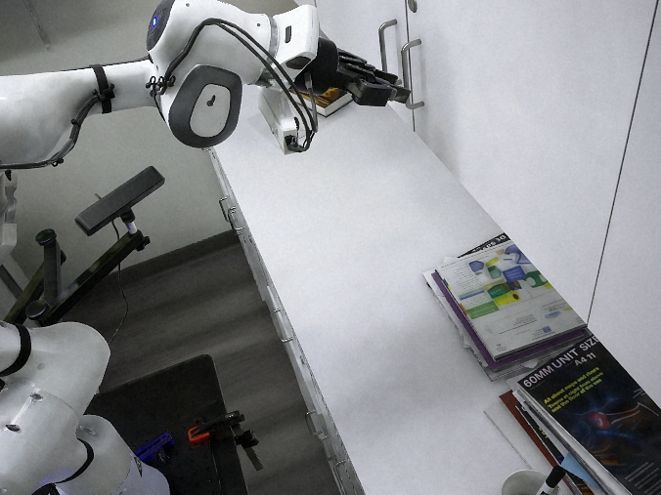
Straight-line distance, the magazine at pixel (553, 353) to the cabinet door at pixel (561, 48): 0.80 m.
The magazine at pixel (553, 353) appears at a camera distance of 1.24 m.
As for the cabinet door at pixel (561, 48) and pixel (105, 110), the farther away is pixel (105, 110).
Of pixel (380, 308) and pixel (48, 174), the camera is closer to pixel (380, 308).
